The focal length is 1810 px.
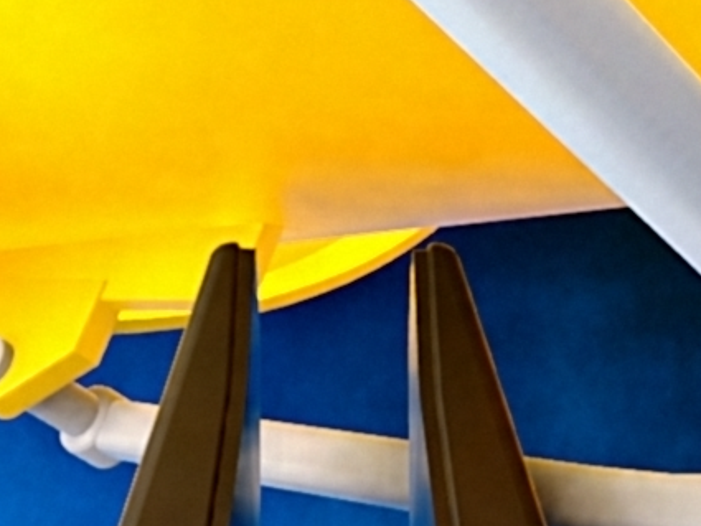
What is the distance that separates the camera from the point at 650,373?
0.226m

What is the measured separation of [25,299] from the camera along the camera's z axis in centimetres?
16.2

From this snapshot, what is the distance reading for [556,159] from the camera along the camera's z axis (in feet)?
0.377

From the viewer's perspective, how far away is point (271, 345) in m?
0.220

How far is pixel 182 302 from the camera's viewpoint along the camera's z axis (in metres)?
0.148

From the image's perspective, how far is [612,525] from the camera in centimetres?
12.2

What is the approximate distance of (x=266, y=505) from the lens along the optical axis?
0.214 m

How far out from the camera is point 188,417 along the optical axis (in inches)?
4.44
